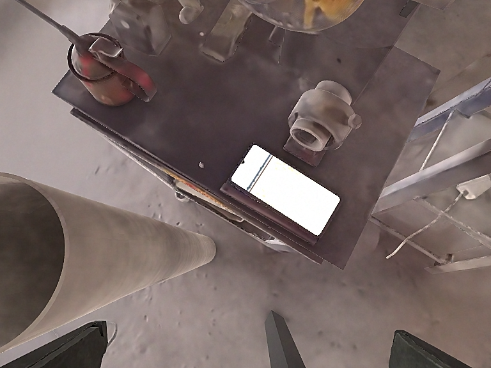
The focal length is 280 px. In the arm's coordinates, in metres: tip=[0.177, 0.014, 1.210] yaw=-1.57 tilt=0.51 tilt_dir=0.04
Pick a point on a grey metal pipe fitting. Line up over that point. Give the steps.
Grey metal pipe fitting: pixel (337, 124)
Where the gripper would land: (253, 258)
Error right in the image ≈ 0.095 m
Error up in the image ≈ 0.176 m
Image right, in the arm's axes = (cos(yaw), sin(yaw)) = (cos(-1.57), sin(-1.57)) = (0.001, -1.000)
Image up, in the arm's axes = (-sin(yaw), cos(yaw)) = (1.000, 0.001)
Move = error right × image right + error up × image up = 0.095 × (0.001, -1.000) + 0.176 × (1.000, 0.001) = (0.176, -0.095) m
Target = tip + move = (0.177, 0.014) + (0.176, -0.095) = (0.353, -0.081) m
Length of the move = √(0.176² + (-0.095)²) = 0.200 m
Lined up before moving (within 0.02 m)? 0.200 ≥ 0.02, so no
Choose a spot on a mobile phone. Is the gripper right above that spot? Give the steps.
Mobile phone: pixel (263, 184)
Where the gripper would land: (253, 258)
Error right in the image ≈ 0.013 m
Error up in the image ≈ 0.127 m
Image right, in the arm's axes = (cos(yaw), sin(yaw)) = (cos(-1.57), sin(-1.57)) = (0.001, -1.000)
Image up, in the arm's axes = (-sin(yaw), cos(yaw)) = (1.000, 0.001)
Move = error right × image right + error up × image up = 0.013 × (0.001, -1.000) + 0.127 × (1.000, 0.001) = (0.127, -0.013) m
Target = tip + move = (0.177, 0.014) + (0.127, -0.013) = (0.304, 0.001) m
Length of the move = √(0.127² + (-0.013)²) = 0.128 m
Lined up (within 0.02 m)? 0.128 ≥ 0.02, so no
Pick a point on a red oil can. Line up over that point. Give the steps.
Red oil can: pixel (96, 68)
Where the gripper would land: (253, 258)
Error right in the image ≈ -0.212 m
Error up in the image ≈ 0.257 m
Image right, in the arm's axes = (cos(yaw), sin(yaw)) = (cos(-1.57), sin(-1.57)) = (0.001, -1.000)
Image up, in the arm's axes = (-sin(yaw), cos(yaw)) = (1.000, 0.001)
Move = error right × image right + error up × image up = -0.212 × (0.001, -1.000) + 0.257 × (1.000, 0.001) = (0.257, 0.212) m
Target = tip + move = (0.177, 0.014) + (0.257, 0.212) = (0.434, 0.226) m
Length of the move = √(0.257² + 0.212²) = 0.333 m
Lined up before moving (within 0.02 m)? 0.333 ≥ 0.02, so no
